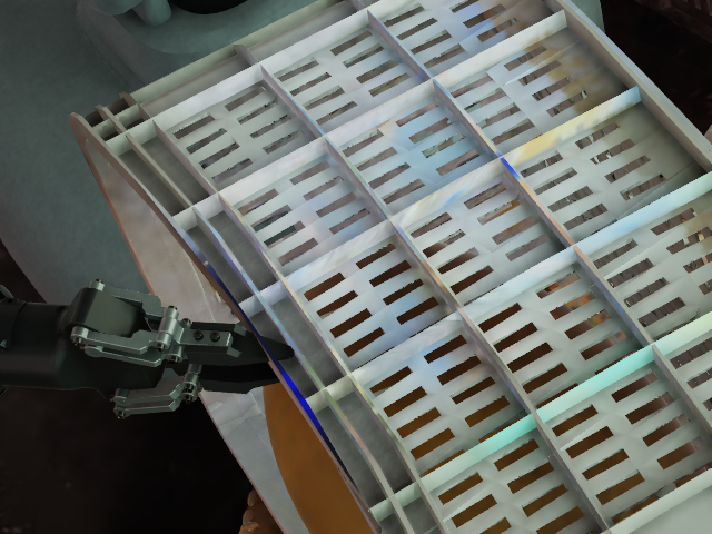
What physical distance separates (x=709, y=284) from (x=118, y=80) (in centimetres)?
74.4

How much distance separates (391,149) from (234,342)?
0.337 m

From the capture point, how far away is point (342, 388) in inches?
50.77

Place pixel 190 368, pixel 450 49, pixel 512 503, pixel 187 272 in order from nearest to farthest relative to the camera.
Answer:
pixel 512 503 < pixel 190 368 < pixel 450 49 < pixel 187 272

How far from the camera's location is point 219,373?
133.7cm

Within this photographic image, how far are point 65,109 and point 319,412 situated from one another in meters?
0.799

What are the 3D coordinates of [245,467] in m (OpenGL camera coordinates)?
(-0.078, -0.142, -1.686)

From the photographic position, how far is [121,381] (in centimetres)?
135.6

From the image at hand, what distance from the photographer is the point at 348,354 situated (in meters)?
1.451

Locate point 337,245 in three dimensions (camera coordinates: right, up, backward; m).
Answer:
(-0.010, 0.012, -1.361)

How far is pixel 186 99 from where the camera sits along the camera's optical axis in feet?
4.798

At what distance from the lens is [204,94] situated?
1.446m

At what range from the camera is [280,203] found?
1.392 meters

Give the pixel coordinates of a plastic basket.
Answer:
[166, 230]

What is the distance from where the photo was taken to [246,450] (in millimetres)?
1695

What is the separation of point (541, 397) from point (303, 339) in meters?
0.145

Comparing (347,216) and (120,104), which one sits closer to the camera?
(347,216)

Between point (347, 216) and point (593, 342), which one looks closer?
point (593, 342)
